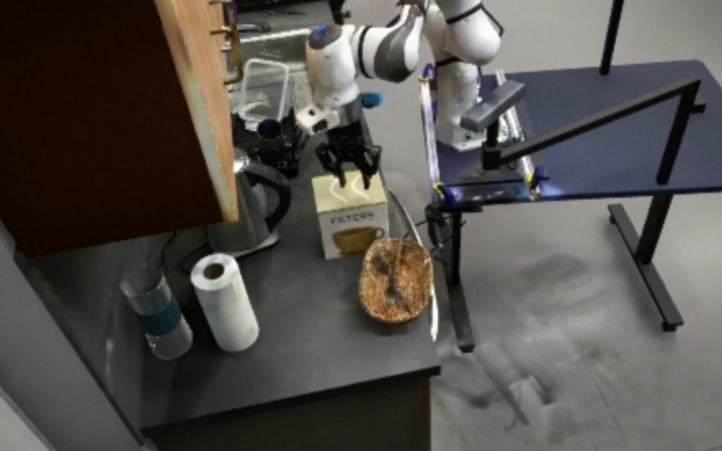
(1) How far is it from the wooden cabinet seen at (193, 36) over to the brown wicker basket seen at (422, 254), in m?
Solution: Looks like 0.80 m.
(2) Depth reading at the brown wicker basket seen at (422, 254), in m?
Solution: Depth: 1.47 m.
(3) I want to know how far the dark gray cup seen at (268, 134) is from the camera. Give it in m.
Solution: It's about 1.69 m away.
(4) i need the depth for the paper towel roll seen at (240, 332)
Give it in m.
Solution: Maybe 1.36 m.
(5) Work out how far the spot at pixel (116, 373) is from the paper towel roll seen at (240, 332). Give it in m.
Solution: Looks like 0.25 m.
